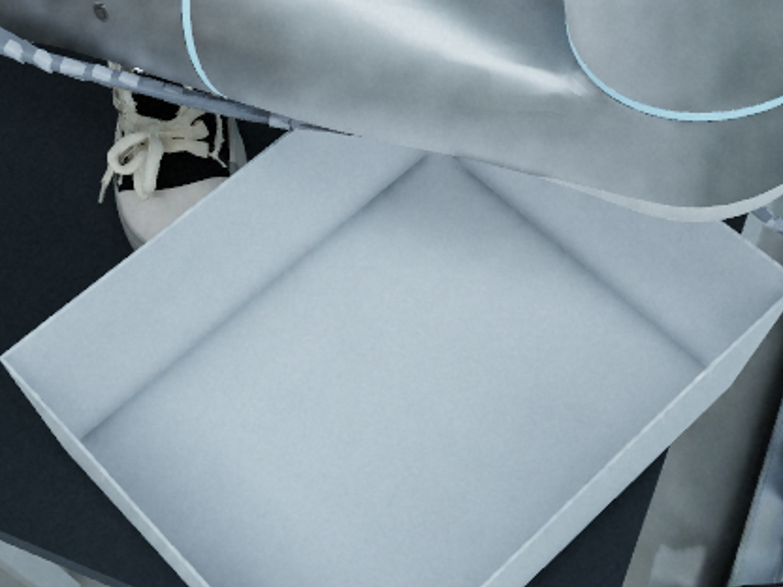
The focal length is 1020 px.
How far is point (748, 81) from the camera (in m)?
0.321
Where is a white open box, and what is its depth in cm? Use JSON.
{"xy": [437, 388], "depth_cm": 72.3}
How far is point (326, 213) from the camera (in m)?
0.748
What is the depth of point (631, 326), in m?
0.733
